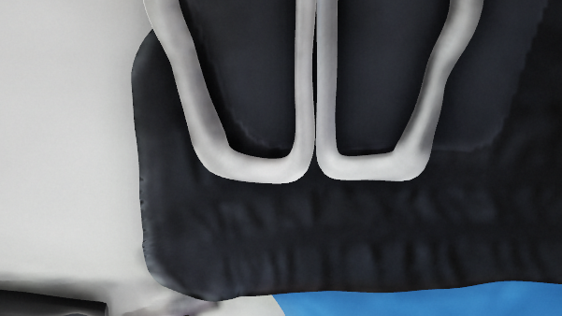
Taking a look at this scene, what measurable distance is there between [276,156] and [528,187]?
0.183 feet

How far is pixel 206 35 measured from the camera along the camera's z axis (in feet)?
0.458

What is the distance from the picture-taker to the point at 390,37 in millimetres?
140

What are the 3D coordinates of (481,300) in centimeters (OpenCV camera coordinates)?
(5.1, 3.6, 16.9)

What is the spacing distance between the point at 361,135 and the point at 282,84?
0.068 feet

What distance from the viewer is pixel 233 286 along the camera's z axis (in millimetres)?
169

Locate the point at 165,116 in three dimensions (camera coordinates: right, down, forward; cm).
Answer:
(-2.6, -0.9, 14.8)

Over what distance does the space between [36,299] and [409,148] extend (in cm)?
10.7

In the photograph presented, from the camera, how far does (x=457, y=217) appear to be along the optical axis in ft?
0.506

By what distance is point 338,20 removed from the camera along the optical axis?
0.456ft

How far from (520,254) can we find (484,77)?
0.045m

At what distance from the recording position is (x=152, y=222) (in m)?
0.161

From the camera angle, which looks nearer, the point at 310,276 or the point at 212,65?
the point at 212,65

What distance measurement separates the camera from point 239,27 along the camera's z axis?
13.9 centimetres

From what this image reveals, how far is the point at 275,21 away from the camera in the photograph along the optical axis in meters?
0.139
